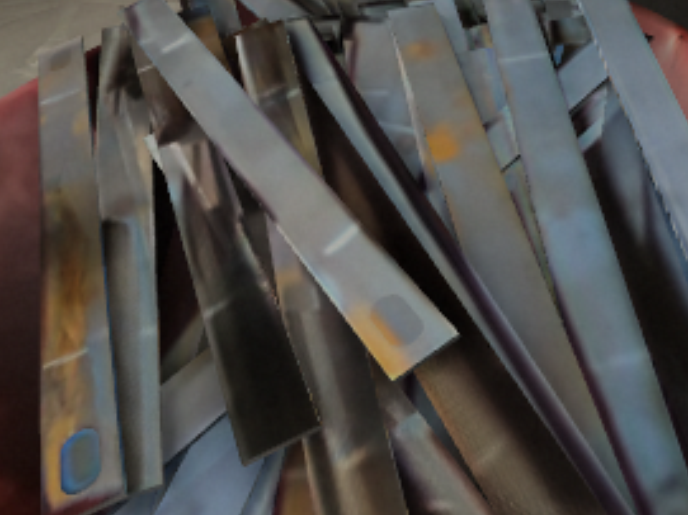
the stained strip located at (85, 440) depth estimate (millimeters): 237
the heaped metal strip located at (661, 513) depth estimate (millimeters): 191
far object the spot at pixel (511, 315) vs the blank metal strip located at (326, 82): blank metal strip located at (326, 82)
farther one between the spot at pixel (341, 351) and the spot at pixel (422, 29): spot at pixel (422, 29)
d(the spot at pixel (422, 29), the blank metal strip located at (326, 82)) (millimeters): 56
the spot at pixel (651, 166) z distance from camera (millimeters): 284
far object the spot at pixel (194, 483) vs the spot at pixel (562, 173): spot at pixel (562, 173)
